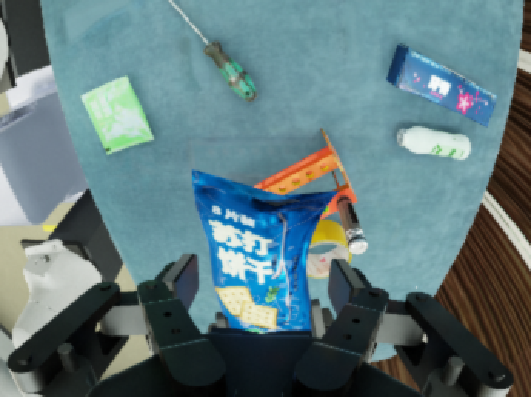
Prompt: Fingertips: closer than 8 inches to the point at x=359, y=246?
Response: yes

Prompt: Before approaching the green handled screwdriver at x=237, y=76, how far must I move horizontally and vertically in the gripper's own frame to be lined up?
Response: left: 1.3 inches, then up: 6.0 inches

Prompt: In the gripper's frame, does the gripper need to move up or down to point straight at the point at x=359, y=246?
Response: down

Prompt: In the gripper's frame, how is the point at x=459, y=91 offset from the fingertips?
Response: right: 9.7 inches, then up: 6.0 inches, then forward: 6.9 inches

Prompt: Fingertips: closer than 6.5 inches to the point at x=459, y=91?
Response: no

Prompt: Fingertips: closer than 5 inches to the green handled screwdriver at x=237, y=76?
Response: no

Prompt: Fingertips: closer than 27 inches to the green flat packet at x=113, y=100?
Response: yes

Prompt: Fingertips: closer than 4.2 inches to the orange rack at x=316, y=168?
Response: no

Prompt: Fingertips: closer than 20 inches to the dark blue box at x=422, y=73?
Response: yes

